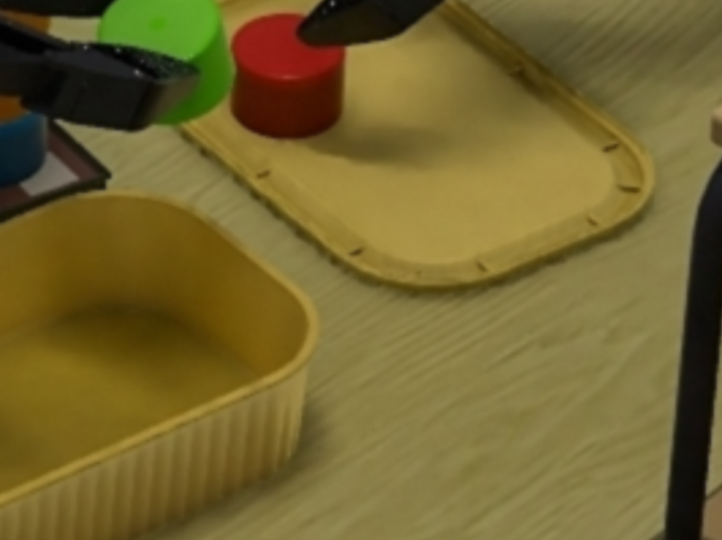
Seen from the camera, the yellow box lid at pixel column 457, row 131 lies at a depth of 10.5 feet.
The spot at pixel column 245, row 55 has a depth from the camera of 10.4 feet.
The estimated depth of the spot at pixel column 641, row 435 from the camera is 9.9 feet.
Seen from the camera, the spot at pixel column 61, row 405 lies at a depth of 9.9 feet.
